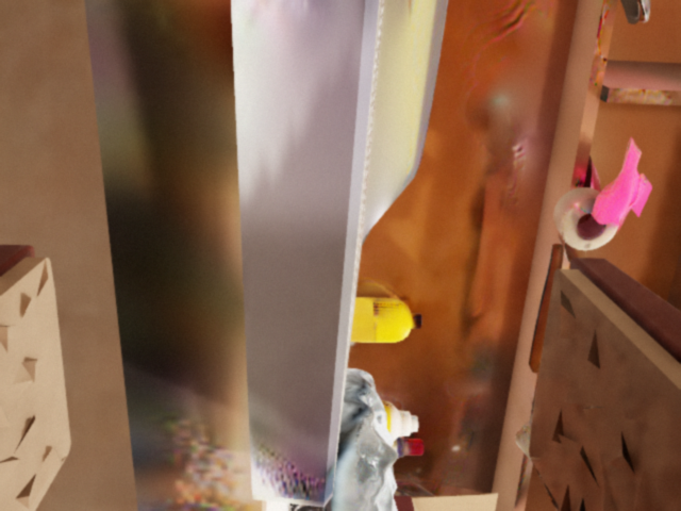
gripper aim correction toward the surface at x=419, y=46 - 3.3 cm to the right, 2.8 cm up
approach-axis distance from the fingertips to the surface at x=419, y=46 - 15.0 cm
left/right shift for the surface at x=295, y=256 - 0.2 cm to the left
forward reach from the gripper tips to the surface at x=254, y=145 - 2.2 cm
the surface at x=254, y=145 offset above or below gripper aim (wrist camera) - 1.9 cm up
